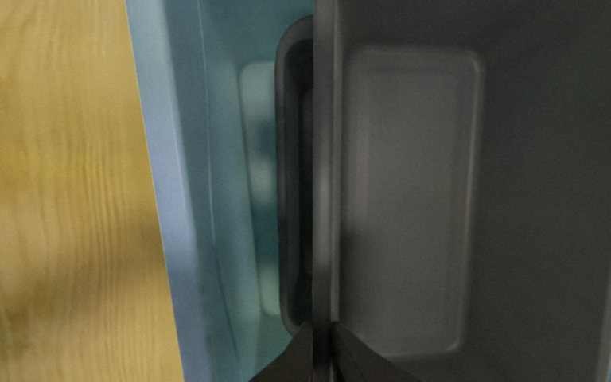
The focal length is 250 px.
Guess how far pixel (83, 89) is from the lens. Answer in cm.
Maybe 23.0 cm.

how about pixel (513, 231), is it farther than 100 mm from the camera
Yes

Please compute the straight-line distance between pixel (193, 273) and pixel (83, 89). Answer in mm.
242 mm or so.

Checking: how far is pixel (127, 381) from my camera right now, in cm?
About 27.1 cm from the camera.

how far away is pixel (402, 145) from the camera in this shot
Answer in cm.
The depth is 14.7 cm.

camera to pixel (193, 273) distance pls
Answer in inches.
Pixel (193, 273) sits about 3.7 in away.

